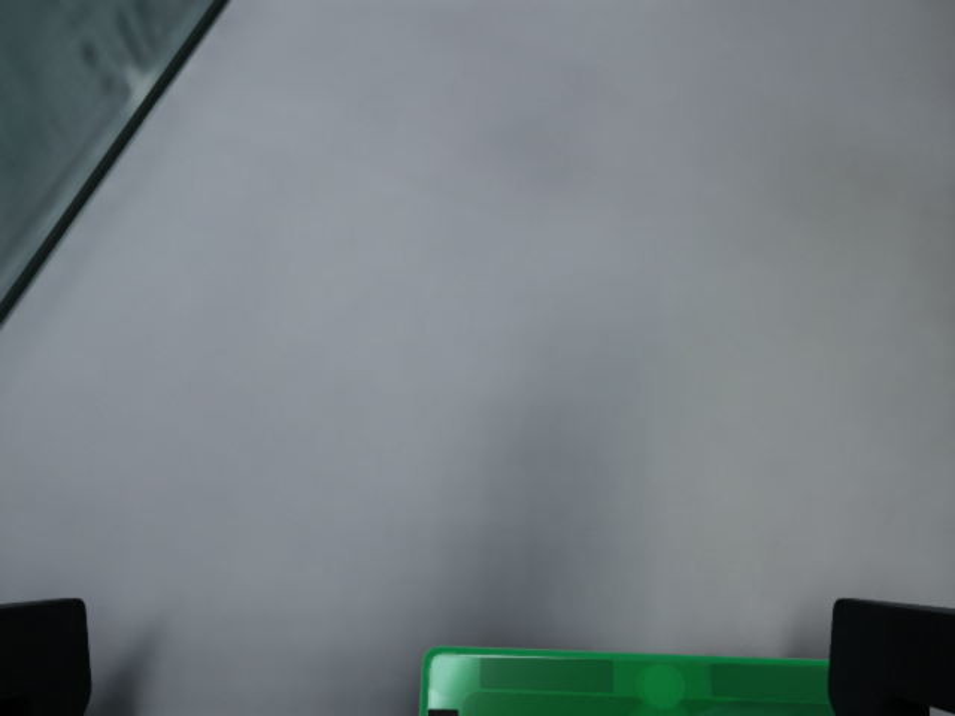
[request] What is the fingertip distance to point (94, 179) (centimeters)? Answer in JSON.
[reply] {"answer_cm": 11.6}
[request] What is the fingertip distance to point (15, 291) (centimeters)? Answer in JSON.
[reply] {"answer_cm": 10.8}
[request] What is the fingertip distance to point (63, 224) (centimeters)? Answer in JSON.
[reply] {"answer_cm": 11.2}
